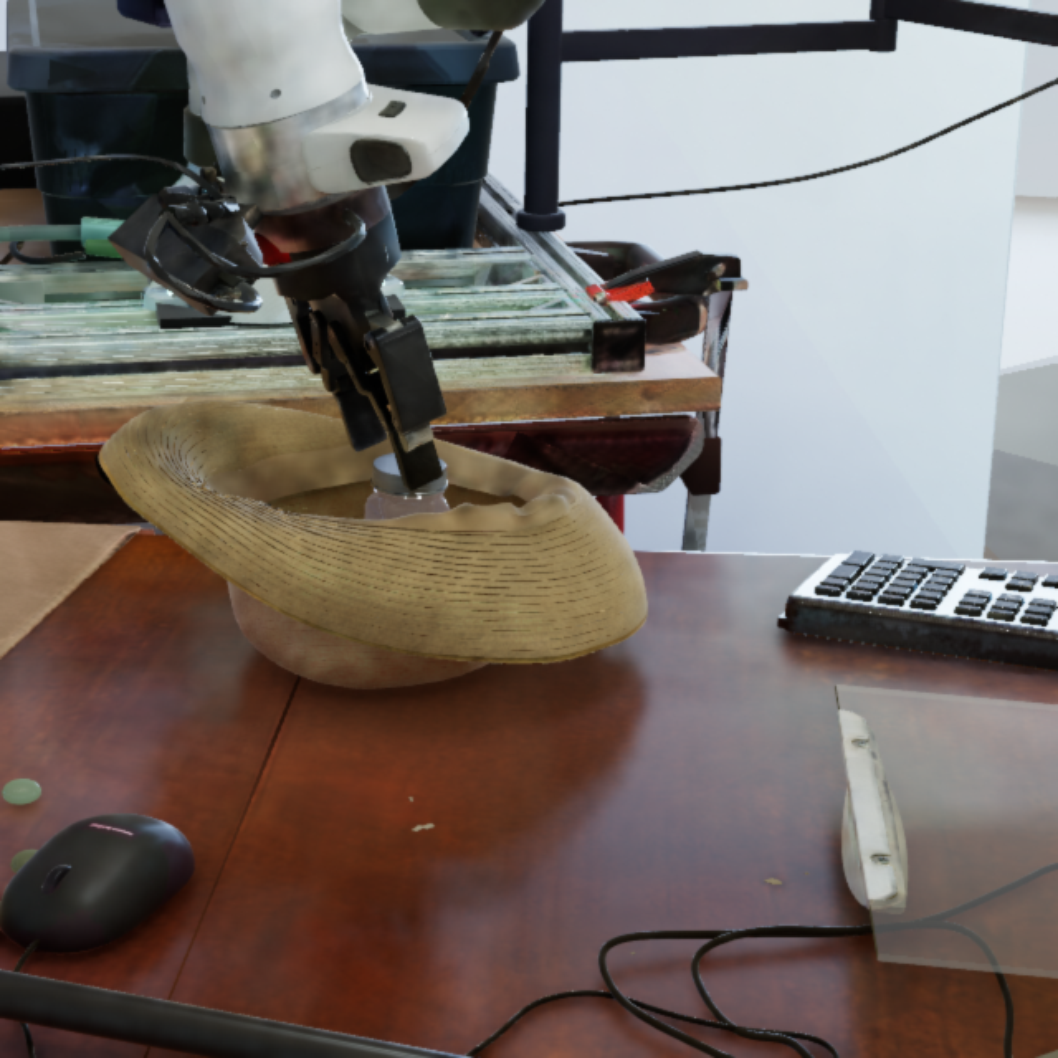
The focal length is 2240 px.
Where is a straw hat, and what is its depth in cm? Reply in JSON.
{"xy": [546, 533], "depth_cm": 122.0}
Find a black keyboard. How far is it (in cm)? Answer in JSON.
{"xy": [1009, 627], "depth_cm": 128.2}
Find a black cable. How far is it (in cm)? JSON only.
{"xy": [756, 931], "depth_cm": 98.0}
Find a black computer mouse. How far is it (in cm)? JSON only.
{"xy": [124, 863], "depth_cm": 98.9}
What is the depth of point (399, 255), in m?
1.209
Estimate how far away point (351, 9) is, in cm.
118.2
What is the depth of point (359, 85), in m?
1.160
